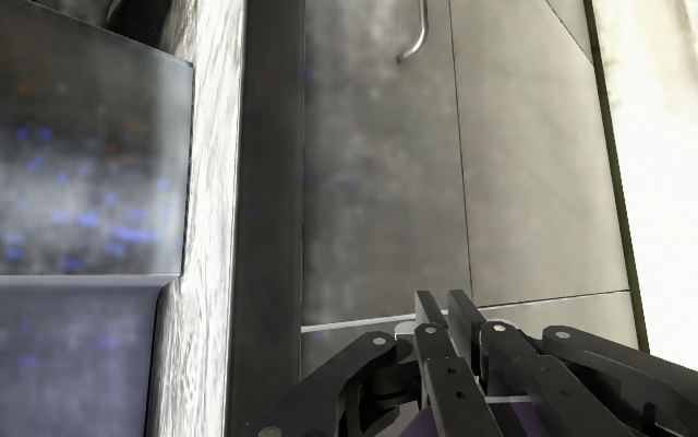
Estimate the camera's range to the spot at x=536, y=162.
approx. 0.421 meters
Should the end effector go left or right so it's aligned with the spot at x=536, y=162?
right
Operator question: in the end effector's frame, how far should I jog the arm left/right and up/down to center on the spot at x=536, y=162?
right 0.181 meters, up 0.071 meters
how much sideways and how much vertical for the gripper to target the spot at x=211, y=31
left 0.133 meters, up 0.152 meters
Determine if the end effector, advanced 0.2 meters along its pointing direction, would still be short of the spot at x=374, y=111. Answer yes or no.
no
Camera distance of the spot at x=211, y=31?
approx. 0.209 meters
